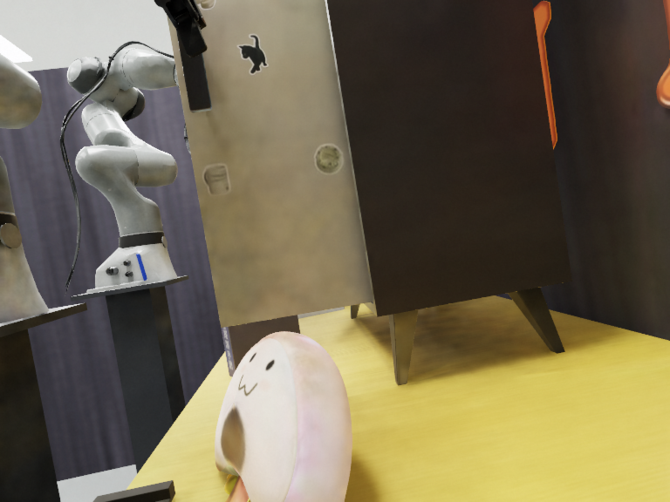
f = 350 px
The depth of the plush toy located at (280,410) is 29.6 centimeters.
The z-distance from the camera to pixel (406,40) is 52.6 centimeters.
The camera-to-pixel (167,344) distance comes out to 101.9 centimeters.
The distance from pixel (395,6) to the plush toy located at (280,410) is 56.2 centimeters.
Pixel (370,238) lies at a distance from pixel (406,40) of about 30.0 centimeters.
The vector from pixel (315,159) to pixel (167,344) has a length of 77.5 centimeters.
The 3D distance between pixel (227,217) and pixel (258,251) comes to 7.0 centimeters.
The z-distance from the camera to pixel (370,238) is 52.5 centimeters.
